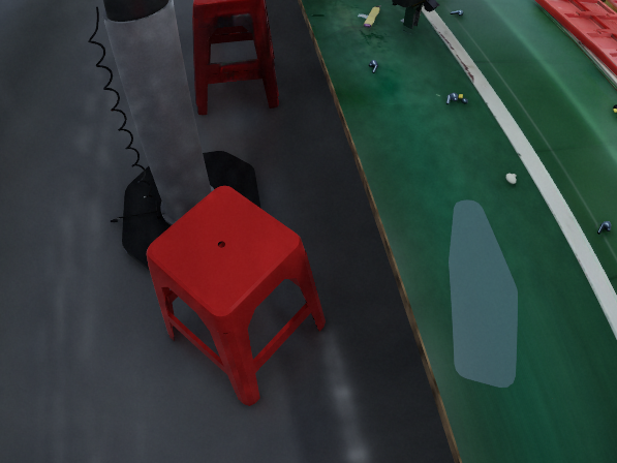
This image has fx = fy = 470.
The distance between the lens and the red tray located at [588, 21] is 1.13m.
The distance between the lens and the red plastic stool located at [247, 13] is 1.66m.
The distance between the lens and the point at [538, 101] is 0.90m.
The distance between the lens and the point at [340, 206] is 1.70m.
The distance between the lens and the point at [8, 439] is 1.18m.
